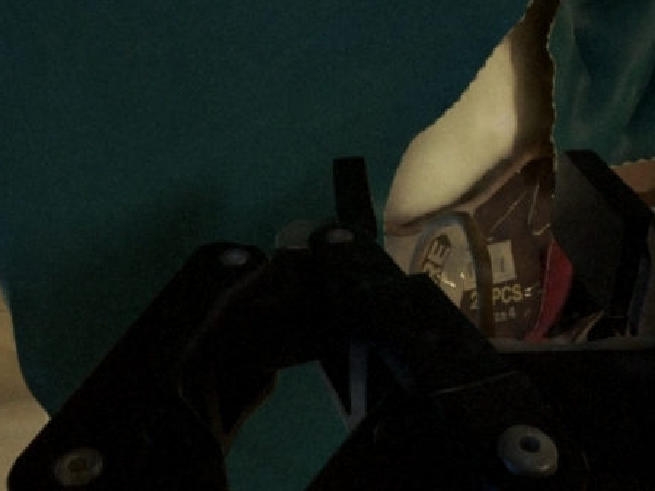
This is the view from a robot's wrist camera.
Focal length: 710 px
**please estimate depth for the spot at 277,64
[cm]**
18.3

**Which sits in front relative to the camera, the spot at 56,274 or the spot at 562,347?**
spot at 562,347

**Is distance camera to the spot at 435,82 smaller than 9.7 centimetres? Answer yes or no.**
No

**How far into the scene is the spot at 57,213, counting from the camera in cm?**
19.5

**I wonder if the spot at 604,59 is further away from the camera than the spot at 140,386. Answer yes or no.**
Yes

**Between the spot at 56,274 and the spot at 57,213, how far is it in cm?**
1.8

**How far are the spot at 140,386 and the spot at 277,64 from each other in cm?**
11.5

